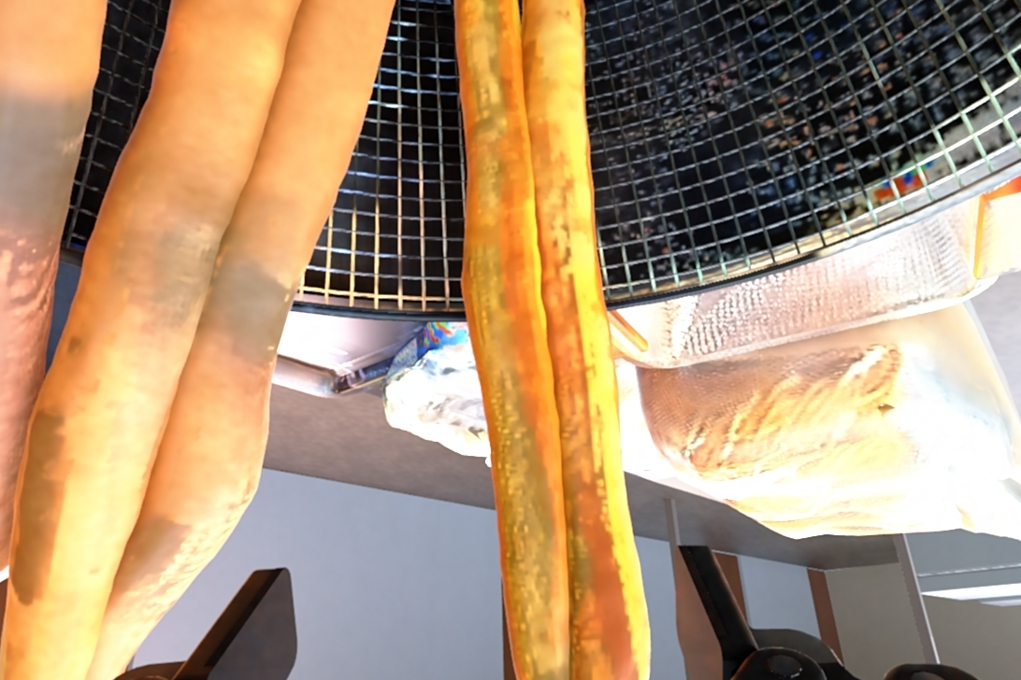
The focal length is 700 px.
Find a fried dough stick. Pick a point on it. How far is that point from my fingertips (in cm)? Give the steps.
Where the fingertips would meet: at (488, 572), depth ≈ 16.0 cm
Fried dough stick: at (581, 547), depth ≈ 26.8 cm
Forward = object depth − fingertip depth = 26.8 − 16.0 = 10.8 cm
Right of the fingertips ≈ 2.6 cm
Down from the fingertips ≈ 3.0 cm
Distance = √(forward² + right² + down²) = √(10.8² + 2.6² + 3.0²) = 11.5 cm
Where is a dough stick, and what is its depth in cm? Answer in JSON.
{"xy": [149, 449], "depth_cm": 24.3}
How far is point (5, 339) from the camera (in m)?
0.222
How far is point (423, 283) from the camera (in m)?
0.328
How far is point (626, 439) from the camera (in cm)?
83.7
